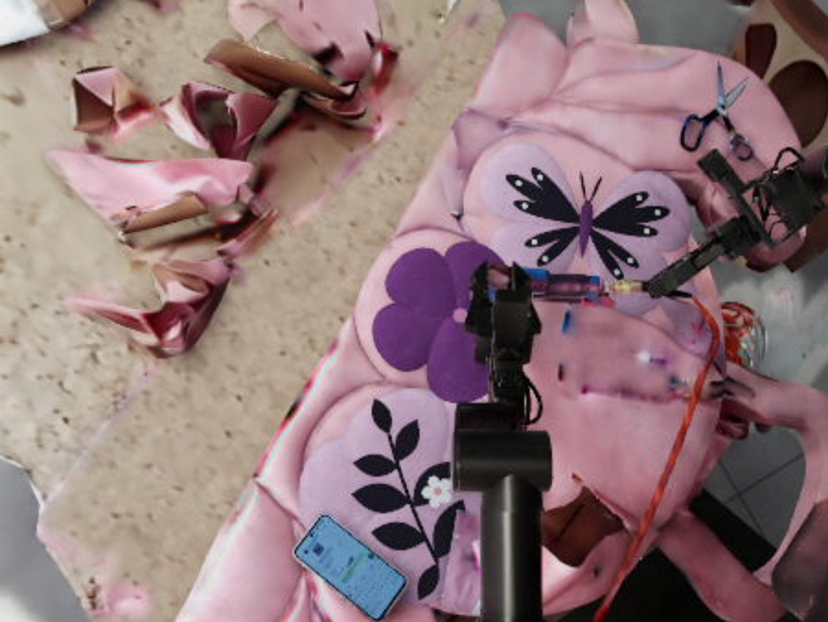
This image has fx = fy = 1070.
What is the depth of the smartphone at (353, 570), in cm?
154.9
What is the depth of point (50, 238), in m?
1.759
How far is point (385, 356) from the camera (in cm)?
167.4
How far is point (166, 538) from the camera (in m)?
1.626
